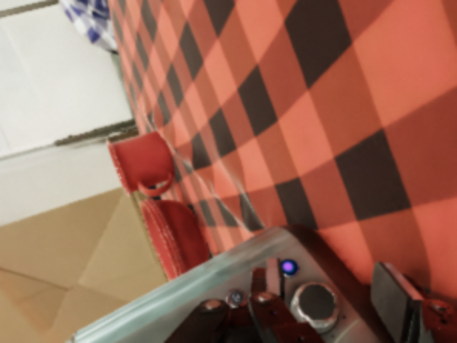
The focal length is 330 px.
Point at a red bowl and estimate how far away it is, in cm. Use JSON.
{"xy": [182, 220], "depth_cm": 49.1}
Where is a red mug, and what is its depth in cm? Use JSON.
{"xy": [136, 165], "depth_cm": 49.8}
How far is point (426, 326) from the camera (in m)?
0.105
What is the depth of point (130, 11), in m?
0.436
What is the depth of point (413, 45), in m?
0.128
